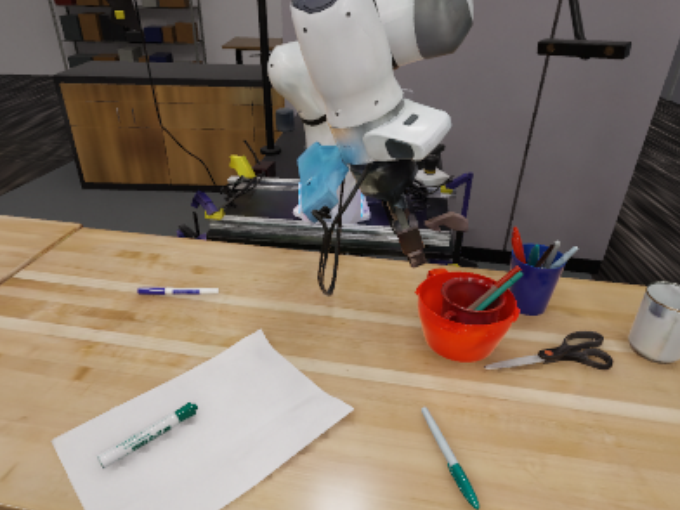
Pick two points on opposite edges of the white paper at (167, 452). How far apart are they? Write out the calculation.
Actual span ≈ 28.9 cm
Endpoints: (85, 508), (296, 367)
Span in the image = √((296 - 85)² + (508 - 367)²) = 254 px
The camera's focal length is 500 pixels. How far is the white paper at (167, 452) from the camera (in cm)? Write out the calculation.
Distance from the camera = focal length · actual span / span in the image = 500 · 28.9 / 254 = 56.9 cm
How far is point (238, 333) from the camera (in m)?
0.757
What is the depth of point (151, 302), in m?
0.825
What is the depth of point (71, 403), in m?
0.633
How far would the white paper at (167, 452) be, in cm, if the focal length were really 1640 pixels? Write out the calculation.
Distance from the camera = focal length · actual span / span in the image = 1640 · 28.9 / 254 = 186.6 cm
